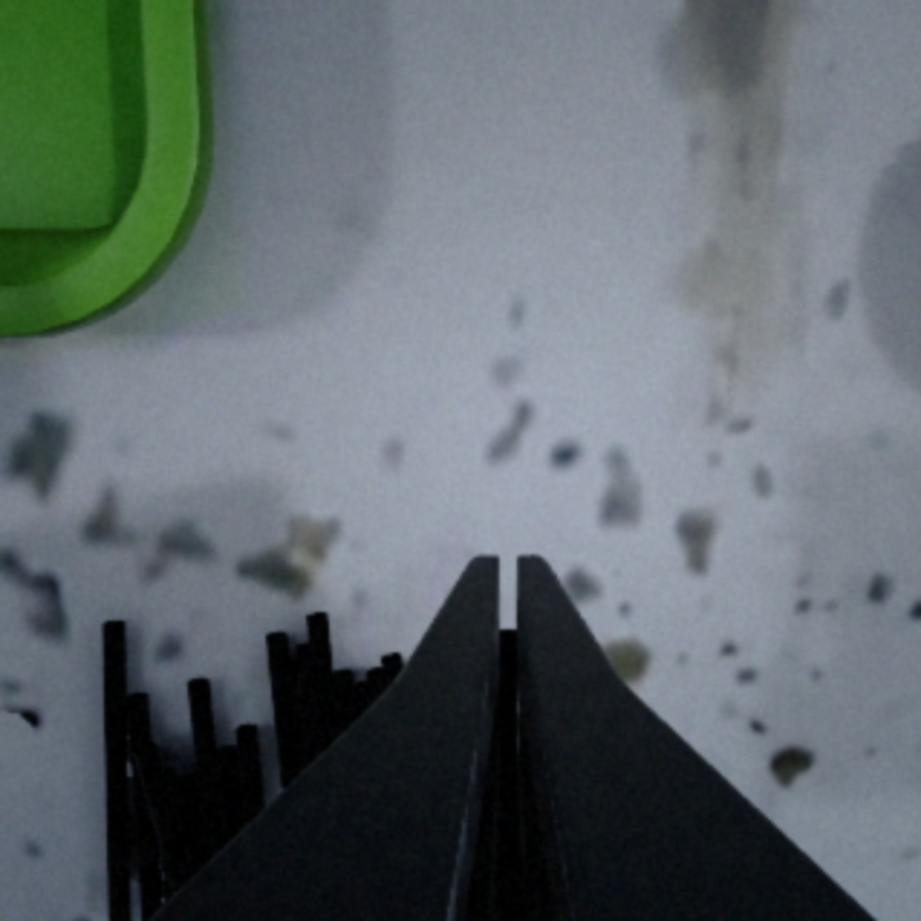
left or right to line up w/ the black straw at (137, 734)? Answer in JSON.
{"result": "left"}

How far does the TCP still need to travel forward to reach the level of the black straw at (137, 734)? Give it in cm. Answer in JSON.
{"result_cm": 6.1}

